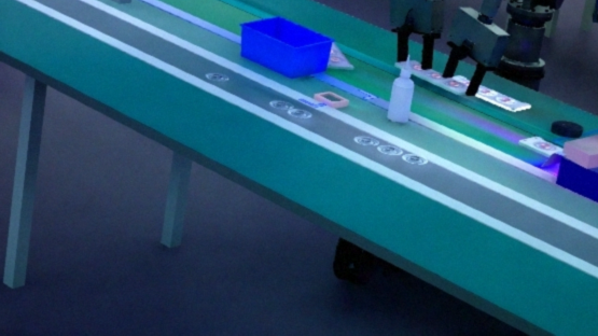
Can you estimate how wide the blue bin at <288, 44> actually is? Answer in a sentence.
Measured across, the blue bin at <288, 44> comes to 0.22 metres.

how far away is the white squeeze bottle at <404, 95> from the camera in this shot
Answer in a sentence.
In this image, the depth of the white squeeze bottle at <404, 95> is roughly 3.82 metres.

Work out how far the black disc at <575, 131> is from the camera's viewpoint. Answer in a sentence.
Along the camera's viewing axis, the black disc at <575, 131> is 3.94 metres out.

What's the as-the-crow-flies distance from the green conveyor belt at <483, 131> to the shiny rectangular box at <589, 162>? Answer in a sentence.
The straight-line distance between the green conveyor belt at <483, 131> and the shiny rectangular box at <589, 162> is 0.38 metres.

